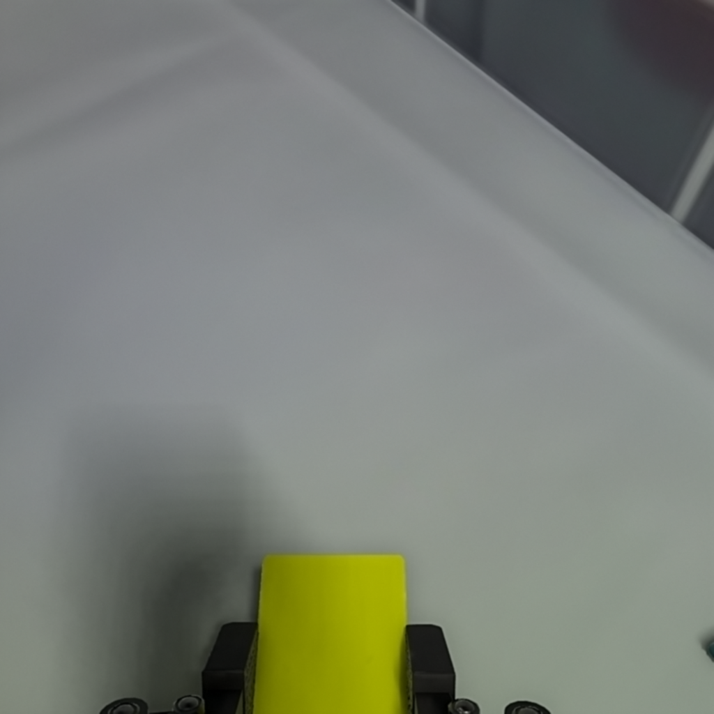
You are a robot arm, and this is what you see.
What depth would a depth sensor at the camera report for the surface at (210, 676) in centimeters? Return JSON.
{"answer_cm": 11.9}
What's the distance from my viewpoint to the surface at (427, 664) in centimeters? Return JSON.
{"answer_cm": 12.1}
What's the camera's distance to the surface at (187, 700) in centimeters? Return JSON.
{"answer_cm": 11.0}
